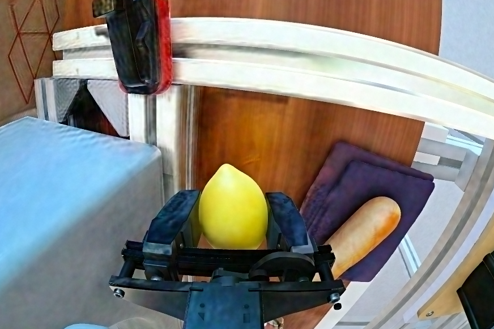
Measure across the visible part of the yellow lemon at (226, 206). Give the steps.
Actual size ≈ 3.7 cm
Opposite edges: (198, 206), (266, 206)
Size in the image = 266 - 198 = 68 px
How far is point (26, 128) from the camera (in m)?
0.145
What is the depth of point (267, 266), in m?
0.083
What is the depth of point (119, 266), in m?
0.107
